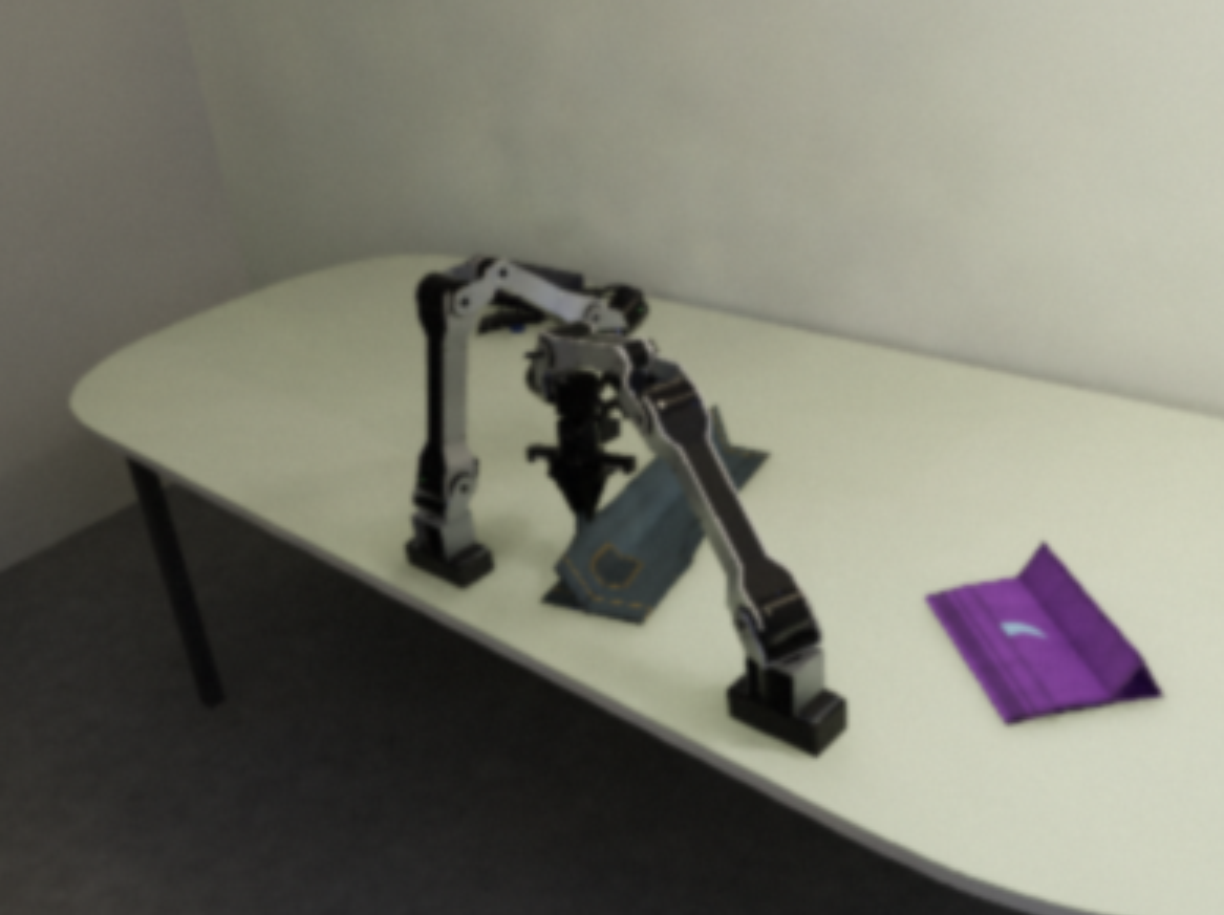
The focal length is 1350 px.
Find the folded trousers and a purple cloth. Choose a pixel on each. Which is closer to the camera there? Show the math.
Folded trousers: at (602, 567), depth ≈ 186.6 cm
Purple cloth: at (1030, 652), depth ≈ 159.2 cm
Comparison: 159.2 < 186.6
Closer: purple cloth
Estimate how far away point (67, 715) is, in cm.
302.9
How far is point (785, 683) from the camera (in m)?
1.501
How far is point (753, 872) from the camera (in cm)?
235.3
